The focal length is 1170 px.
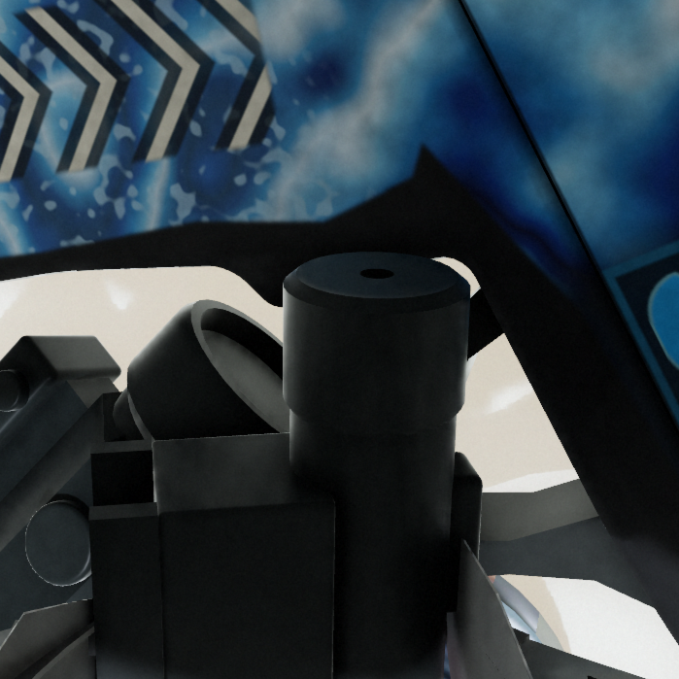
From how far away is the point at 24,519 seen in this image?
5.69 inches

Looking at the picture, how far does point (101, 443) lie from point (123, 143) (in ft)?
0.12

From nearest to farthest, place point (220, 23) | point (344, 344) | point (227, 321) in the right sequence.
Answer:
point (344, 344), point (220, 23), point (227, 321)

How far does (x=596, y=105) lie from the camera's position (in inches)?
4.38

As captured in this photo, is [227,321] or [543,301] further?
[227,321]

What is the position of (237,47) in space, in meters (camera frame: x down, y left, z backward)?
(-0.031, 0.011, -0.124)

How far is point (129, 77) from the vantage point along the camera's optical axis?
130 mm

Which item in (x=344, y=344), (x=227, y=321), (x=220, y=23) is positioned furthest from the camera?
(x=227, y=321)

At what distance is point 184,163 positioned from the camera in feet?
0.43

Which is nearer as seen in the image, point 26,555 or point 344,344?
point 344,344

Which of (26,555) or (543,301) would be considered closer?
(543,301)

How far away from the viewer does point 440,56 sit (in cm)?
11.6

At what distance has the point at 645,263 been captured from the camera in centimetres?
11.5

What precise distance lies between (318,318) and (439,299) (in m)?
0.01

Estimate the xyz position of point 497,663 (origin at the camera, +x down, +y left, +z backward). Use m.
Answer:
(0.027, -0.013, -0.101)

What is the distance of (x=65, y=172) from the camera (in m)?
0.14

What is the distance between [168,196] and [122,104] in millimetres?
12

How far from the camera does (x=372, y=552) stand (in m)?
0.11

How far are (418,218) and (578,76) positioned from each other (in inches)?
0.88

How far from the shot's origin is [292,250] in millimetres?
130

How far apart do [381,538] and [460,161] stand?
0.127ft

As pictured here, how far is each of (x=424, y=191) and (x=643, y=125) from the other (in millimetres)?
23

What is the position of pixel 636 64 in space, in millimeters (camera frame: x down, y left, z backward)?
(-26, -28, -109)
